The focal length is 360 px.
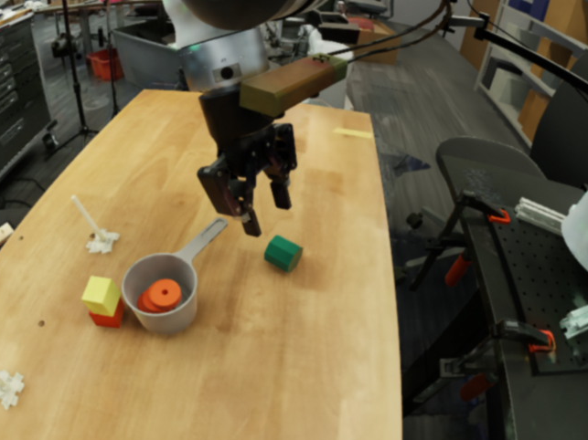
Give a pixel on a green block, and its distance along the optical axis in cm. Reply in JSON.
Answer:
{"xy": [283, 257], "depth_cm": 45.1}

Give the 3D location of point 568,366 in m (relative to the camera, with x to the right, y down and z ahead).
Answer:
(0.336, 0.179, 0.319)

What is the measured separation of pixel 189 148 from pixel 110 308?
15.39 inches

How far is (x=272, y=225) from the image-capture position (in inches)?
21.05

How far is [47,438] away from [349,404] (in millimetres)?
334

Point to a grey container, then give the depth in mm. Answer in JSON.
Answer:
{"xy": [155, 267], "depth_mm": 407}

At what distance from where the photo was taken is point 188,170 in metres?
0.611

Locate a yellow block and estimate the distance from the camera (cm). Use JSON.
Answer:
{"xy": [104, 294], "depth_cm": 34.6}

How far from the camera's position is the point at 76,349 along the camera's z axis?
348 mm

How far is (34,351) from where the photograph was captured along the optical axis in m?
0.330

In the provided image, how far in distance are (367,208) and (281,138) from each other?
23.0 cm

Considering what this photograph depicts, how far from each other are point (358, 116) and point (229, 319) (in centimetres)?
60.9

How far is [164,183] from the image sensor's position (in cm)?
57.8

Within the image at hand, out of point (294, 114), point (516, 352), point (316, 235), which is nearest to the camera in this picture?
point (516, 352)

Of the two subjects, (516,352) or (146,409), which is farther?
(516,352)

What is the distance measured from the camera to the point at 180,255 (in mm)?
399

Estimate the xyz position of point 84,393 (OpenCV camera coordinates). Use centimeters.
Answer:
(-22.7, 19.4, 31.2)

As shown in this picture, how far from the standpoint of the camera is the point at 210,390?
13.59 inches

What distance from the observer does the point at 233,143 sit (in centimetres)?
35.5

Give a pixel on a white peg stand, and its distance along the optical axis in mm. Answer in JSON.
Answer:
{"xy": [7, 392], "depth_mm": 282}

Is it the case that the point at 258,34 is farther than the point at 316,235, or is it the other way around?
the point at 316,235
